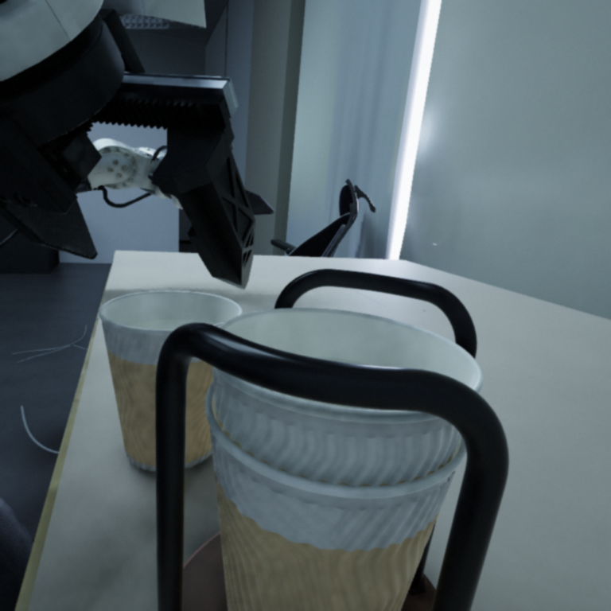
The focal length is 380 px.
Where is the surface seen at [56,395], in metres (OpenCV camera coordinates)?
(-1.083, 0.390, 1.658)

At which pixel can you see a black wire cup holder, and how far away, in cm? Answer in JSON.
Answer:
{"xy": [491, 462], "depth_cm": 6.0}

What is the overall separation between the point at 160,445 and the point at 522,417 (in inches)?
11.88

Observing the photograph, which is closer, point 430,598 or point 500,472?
point 500,472

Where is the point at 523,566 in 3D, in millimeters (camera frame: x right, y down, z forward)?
(98, 117, 171)

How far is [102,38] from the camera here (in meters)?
0.105

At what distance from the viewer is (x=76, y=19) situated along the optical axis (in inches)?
3.54

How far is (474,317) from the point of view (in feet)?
1.892

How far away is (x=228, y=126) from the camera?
119mm

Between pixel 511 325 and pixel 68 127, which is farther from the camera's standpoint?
pixel 511 325

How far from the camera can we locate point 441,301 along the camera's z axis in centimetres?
12.2

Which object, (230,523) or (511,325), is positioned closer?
(230,523)

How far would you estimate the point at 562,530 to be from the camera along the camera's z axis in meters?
0.193

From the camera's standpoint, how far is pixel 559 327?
0.571m

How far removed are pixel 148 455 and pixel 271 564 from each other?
13.5 cm

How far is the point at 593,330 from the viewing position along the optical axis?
57.2 centimetres

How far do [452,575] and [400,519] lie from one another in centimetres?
1.5
